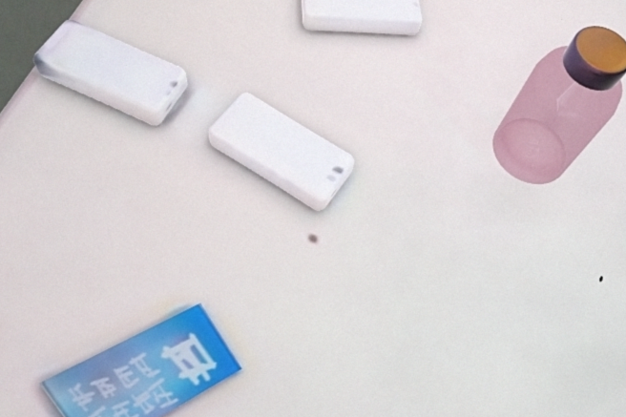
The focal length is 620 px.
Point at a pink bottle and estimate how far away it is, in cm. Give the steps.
Location: (534, 154)
Edge pixels: (516, 96), (589, 143)
Apparent span = √((589 − 516)² + (143 − 96)²) = 87 px
Real span ≈ 9.2 cm
Distance = focal length × real span / apparent span = 620 × 9.2 / 87 = 65.6 cm
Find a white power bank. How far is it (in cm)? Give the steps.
Location: (148, 77)
Edge pixels: (45, 42), (176, 100)
Apparent span = √((176 − 45)² + (100 − 42)²) = 143 px
Real span ≈ 15.3 cm
Distance = focal length × real span / apparent span = 620 × 15.3 / 143 = 66.3 cm
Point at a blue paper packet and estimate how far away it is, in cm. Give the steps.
Location: (127, 395)
Edge pixels: (120, 342), (163, 414)
Apparent span = √((163 − 120)² + (414 − 342)²) = 84 px
Real span ≈ 7.9 cm
Distance = focal length × real span / apparent span = 620 × 7.9 / 84 = 58.3 cm
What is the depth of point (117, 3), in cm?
75.5
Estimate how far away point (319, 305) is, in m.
0.632
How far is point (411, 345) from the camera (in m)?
0.631
